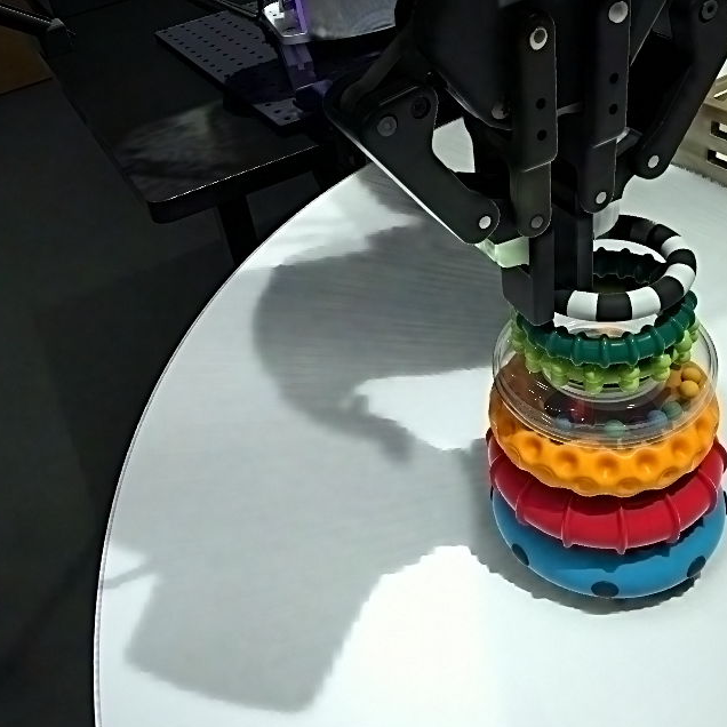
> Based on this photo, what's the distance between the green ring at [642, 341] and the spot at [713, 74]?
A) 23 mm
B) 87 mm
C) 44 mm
B
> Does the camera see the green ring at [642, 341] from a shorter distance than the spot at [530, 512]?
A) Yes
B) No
A
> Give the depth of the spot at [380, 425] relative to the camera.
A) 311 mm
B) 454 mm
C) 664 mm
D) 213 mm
B
